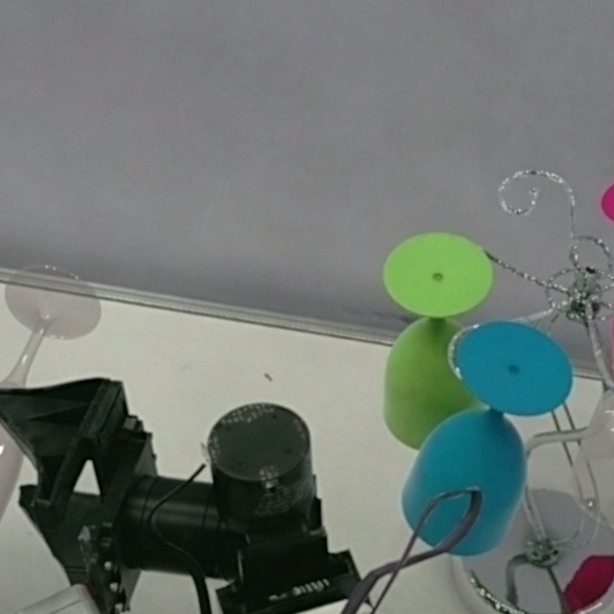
**At what distance from the camera does point column 556, row 585 appear?**
991 millimetres

**Depth to the blue wine glass located at column 496, row 354, please.**
752 millimetres

**For this photo, is point column 72, row 439 or point column 378, row 62 closer to the camera?**
point column 72, row 439

